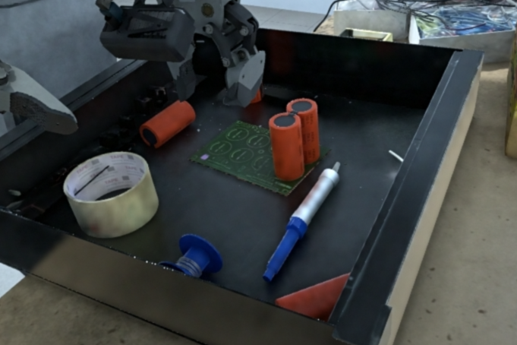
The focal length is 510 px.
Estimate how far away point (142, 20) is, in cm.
38.0
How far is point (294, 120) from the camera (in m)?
0.559
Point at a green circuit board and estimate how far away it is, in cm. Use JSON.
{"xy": [237, 146], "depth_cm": 65.4}
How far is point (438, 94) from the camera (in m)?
0.552
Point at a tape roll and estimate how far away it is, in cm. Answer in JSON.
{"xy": [99, 213], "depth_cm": 51.9}
